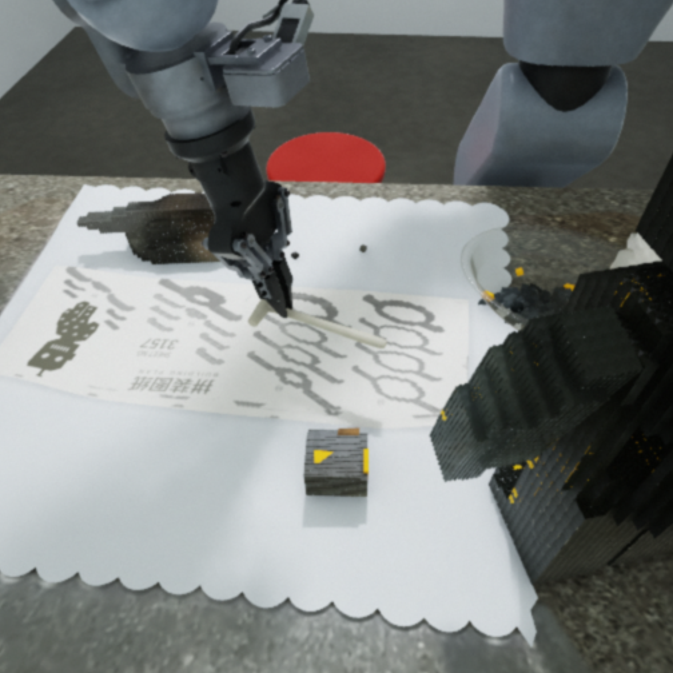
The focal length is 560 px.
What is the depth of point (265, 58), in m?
0.351
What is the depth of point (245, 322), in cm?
64.6
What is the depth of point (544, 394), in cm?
27.3
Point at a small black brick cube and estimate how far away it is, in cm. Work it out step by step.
Pixel: (355, 454)
Opposite edges: (335, 430), (335, 496)
Span in pixels = 496 - 430 = 66 px
Actual span: about 5.9 cm
Distance from the camera = focal length * actual span / span in pixels = 560 * 5.9 / 66 = 50.1 cm
